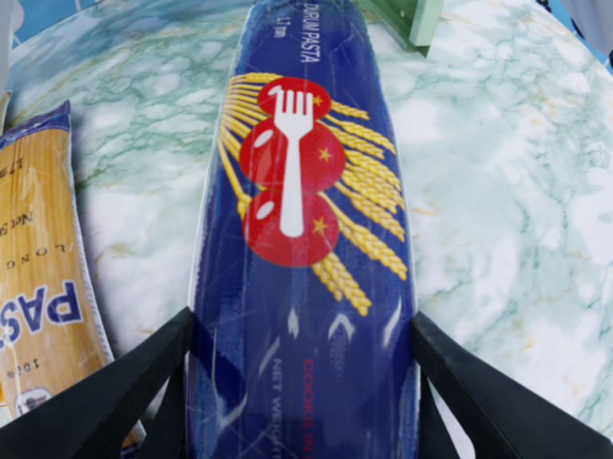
what is distance of pixel (566, 379) to the camera
Report lengths in mm.
104 millimetres
Estimate how far from the lens pixel (478, 420) is. Report lengths in mm.
44 millimetres
Estimate the real-world distance between pixel (339, 95) and pixel (478, 420). Report lengths in mm.
115 millimetres
Which is nearest the camera out of pixel (252, 250) and pixel (339, 95)?
pixel (252, 250)
